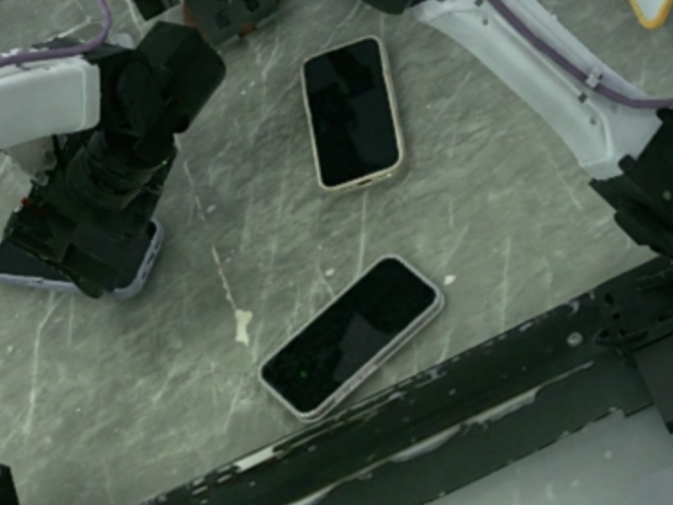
- lens-to-surface at (613, 25) distance: 2.33m
- true distance the black phone seen at (294, 379) to the surface at (296, 169): 0.22m
- estimated depth of the black phone seen at (294, 379): 2.23m
